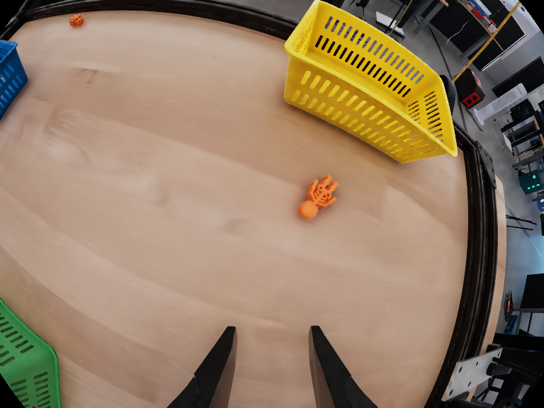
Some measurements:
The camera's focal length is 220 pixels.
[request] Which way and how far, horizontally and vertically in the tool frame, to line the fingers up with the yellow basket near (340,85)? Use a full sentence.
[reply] It's 4.4 centimetres right and 11.8 centimetres up in the gripper's frame.
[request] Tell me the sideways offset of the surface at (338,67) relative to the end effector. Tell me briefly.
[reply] Probably 7.0 centimetres right.
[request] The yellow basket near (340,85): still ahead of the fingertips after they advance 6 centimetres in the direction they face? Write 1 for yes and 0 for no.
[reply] 1
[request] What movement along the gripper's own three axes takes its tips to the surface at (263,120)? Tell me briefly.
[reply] It's 0.6 centimetres left, 9.1 centimetres up and 11.1 centimetres forward.
